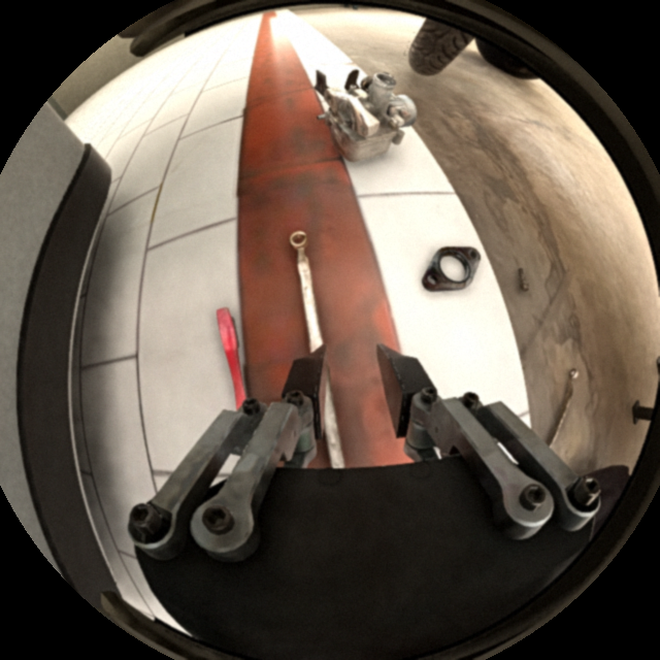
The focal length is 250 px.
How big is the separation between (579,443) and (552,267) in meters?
0.22

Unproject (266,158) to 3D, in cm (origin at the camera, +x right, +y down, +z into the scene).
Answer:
(-6.7, -18.0, 21.5)

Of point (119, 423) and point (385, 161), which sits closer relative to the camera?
point (119, 423)

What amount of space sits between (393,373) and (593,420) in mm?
330

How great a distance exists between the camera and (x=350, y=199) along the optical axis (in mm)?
195

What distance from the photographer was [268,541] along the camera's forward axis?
0.103ft

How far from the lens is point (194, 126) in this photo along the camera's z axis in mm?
252

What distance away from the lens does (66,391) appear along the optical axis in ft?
0.34

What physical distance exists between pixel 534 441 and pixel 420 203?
0.21 metres

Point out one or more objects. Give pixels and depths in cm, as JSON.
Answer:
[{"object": "grey metal carburetor", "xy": [371, 118], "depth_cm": 14.5}, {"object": "red stick", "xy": [223, 318], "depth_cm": 15.9}, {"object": "silver ring wrench", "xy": [301, 258], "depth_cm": 17.0}, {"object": "dark diamond-shaped flange", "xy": [466, 252], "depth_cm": 17.5}]

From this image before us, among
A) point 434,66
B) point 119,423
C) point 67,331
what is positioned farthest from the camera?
point 434,66

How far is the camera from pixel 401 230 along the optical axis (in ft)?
0.61

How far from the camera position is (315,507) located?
0.127 feet

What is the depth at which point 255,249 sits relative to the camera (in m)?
0.19

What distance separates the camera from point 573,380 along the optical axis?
0.19 m

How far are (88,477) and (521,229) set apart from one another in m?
0.58

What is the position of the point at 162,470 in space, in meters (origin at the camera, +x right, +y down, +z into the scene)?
(-0.135, 0.114, 0.149)

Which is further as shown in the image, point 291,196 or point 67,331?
point 291,196
